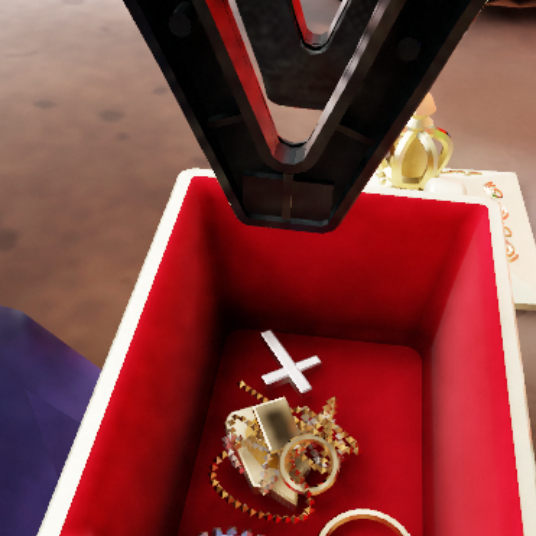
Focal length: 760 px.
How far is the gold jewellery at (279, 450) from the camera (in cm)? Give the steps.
Physical span ≈ 2.3 cm
Edge pixels: (229, 434), (339, 471)
Span in pixels = sqrt((339 - 229)^2 + (471 - 434)^2) = 116 px
Distance from the camera = focal length * physical span / span in pixels = 760 * 2.3 / 116 = 15.1 cm
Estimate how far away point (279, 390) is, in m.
0.166
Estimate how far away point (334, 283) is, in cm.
17.1
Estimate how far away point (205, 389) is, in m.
0.163
